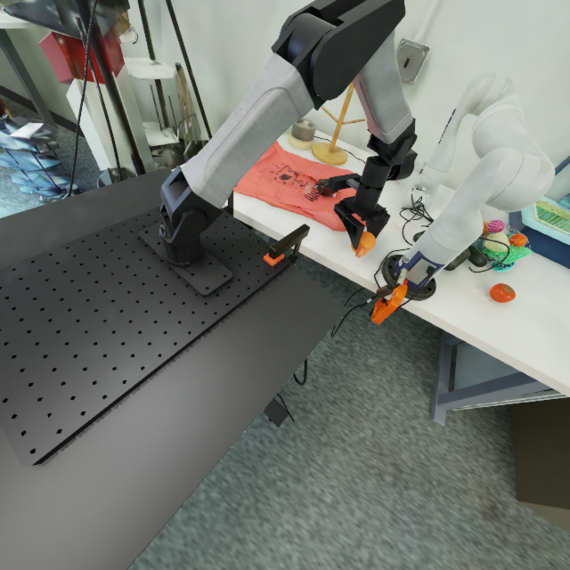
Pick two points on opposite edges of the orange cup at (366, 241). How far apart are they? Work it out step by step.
Physical size ≈ 6.4 cm
Edge pixels: (355, 252), (373, 235)
Size in pixels = √((373 - 355)² + (252 - 235)²) = 25 px
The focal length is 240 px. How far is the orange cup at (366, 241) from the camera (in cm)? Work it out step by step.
Depth = focal length × physical size / size in pixels = 240 × 6.4 / 25 = 61.4 cm
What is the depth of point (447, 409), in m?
1.237
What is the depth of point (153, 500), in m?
0.268
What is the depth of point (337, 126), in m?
0.936
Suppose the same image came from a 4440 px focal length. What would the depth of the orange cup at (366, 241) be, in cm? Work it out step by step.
Depth = focal length × physical size / size in pixels = 4440 × 6.4 / 25 = 1136.6 cm
